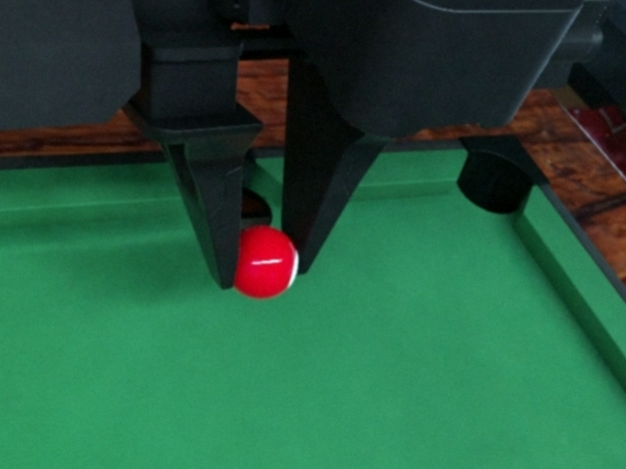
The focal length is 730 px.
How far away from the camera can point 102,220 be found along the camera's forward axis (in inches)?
12.00

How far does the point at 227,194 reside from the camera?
0.213 metres

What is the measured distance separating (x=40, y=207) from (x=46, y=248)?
1.6 cm

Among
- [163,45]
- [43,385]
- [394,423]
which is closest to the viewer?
[163,45]

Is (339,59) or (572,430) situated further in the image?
(572,430)

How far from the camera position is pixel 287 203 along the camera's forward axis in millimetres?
254

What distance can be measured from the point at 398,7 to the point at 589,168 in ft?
1.506

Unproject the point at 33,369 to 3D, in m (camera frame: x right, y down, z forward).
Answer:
(-0.097, 0.047, 0.253)

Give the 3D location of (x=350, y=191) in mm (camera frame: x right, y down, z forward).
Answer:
(12, -14, 239)

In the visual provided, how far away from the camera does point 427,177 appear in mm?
368

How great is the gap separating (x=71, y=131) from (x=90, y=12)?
276mm

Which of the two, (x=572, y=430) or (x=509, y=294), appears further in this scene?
(x=509, y=294)

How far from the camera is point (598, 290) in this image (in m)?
0.347

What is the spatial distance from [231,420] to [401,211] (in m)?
0.150

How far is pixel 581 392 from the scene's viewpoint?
1.047 ft

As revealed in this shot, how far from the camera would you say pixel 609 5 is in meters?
0.165

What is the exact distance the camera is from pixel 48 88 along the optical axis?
0.508 feet
